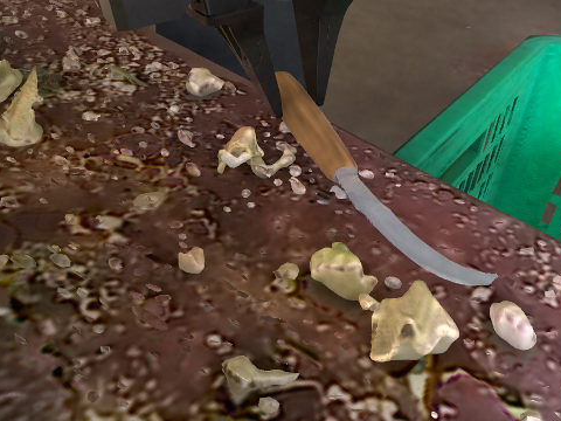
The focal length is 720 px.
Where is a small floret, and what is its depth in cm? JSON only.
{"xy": [348, 277], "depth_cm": 33.1}
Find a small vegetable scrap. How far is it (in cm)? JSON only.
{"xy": [506, 322], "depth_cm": 32.0}
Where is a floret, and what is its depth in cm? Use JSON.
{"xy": [402, 332], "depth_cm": 30.8}
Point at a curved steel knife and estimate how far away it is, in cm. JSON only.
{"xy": [297, 109], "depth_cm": 40.6}
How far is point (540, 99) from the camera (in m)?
0.637
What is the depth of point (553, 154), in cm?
65.7
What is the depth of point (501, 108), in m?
0.564
